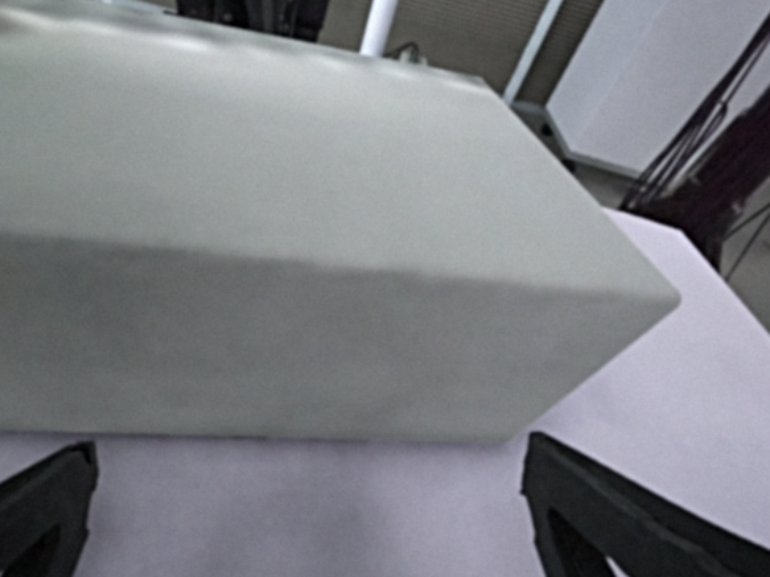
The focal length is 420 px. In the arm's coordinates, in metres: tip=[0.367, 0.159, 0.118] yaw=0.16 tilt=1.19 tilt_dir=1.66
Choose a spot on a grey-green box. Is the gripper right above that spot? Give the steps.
Grey-green box: at (112, 174)
Going straight down, the gripper lands at: (281, 532)
Gap right in the picture ≈ -0.051 m
Gap up in the picture ≈ 0.043 m
Picture right, in the arm's axes = (cos(yaw), sin(yaw)) = (cos(0.16), sin(0.16)) = (0.987, 0.159)
Picture up, in the arm's axes = (-sin(yaw), cos(yaw)) = (-0.159, 0.987)
Move = gap right · picture right + gap up · picture up = -0.051 · (0.987, 0.159) + 0.043 · (-0.159, 0.987) = (-0.057, 0.034) m
Goal = tip + move = (0.367, 0.159) + (-0.057, 0.034) = (0.310, 0.193) m
Distance to move = √((-0.057)² + 0.034²) = 0.066 m
Lined up (within 0.02 m)? 0.066 ≥ 0.02, so no
